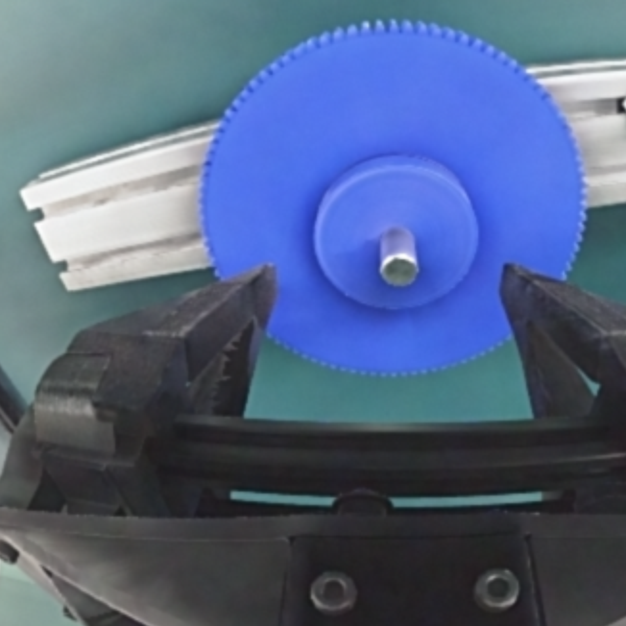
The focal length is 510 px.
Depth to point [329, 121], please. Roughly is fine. Maybe 6 inches.
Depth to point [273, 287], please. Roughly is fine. Maybe 6 inches.
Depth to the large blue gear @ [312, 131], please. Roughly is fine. Maybe 7 inches.
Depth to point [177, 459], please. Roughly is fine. Maybe 3 inches.
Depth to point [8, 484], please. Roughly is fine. Maybe 3 inches.
